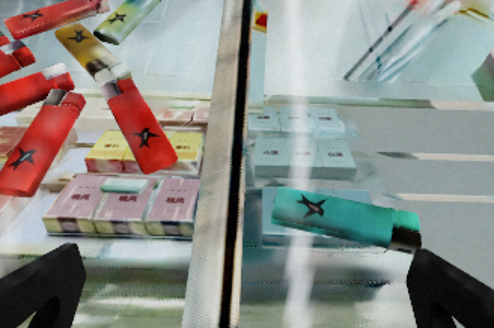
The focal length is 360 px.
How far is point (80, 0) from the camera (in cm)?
30.6
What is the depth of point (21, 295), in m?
0.080
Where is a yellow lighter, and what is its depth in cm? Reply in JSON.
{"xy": [86, 42], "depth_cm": 27.4}
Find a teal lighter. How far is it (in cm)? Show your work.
Location: (317, 206)
Endpoints: (274, 203), (421, 235)
Size in pixels = √((421 - 274)² + (235 - 203)²) = 150 px
Actual size ≈ 8.0 cm
Depth = focal length × actual size / size in pixels = 360 × 8.0 / 150 = 19.2 cm
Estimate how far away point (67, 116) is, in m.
0.232
